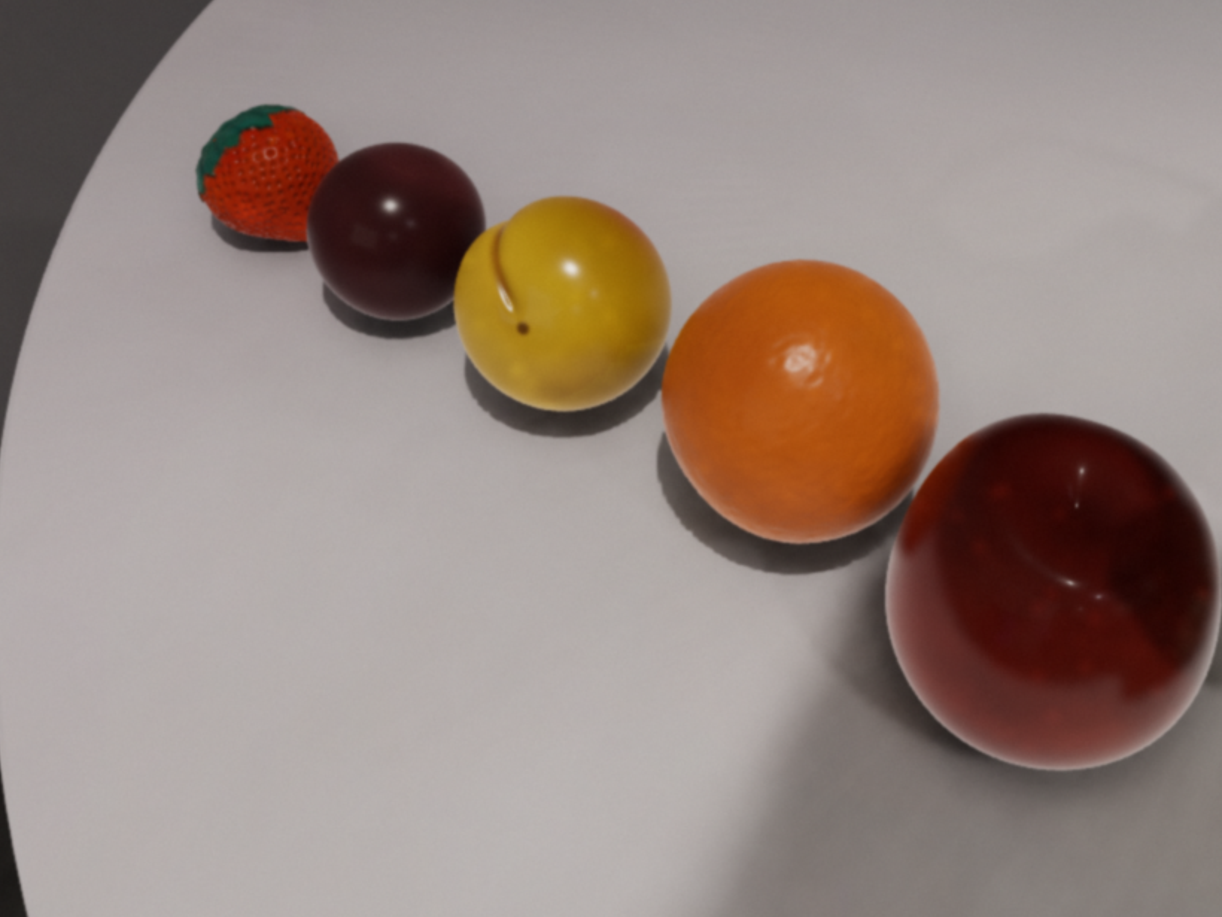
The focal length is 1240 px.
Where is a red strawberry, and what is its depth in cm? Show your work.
Position in the image: (251, 169)
Edges: (238, 232), (290, 105)
Apparent size = sqrt((290 - 238)**2 + (232 - 105)**2) = 137 px
Actual size ~ 4.4 cm
Distance = focal length * actual size / apparent size = 1240 * 4.4 / 137 = 39.8 cm
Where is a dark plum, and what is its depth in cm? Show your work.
Position in the image: (382, 202)
Edges: (355, 308), (428, 147)
Apparent size = sqrt((428 - 355)**2 + (308 - 147)**2) = 177 px
Actual size ~ 5.2 cm
Distance = focal length * actual size / apparent size = 1240 * 5.2 / 177 = 36.4 cm
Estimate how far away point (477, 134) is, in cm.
45.4
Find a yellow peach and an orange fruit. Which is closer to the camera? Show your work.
Yellow peach: at (520, 312), depth ~ 32.3 cm
Orange fruit: at (811, 452), depth ~ 28.6 cm
Comparison: 28.6 < 32.3
Answer: orange fruit
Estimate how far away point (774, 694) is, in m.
0.303
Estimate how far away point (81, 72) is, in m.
1.025
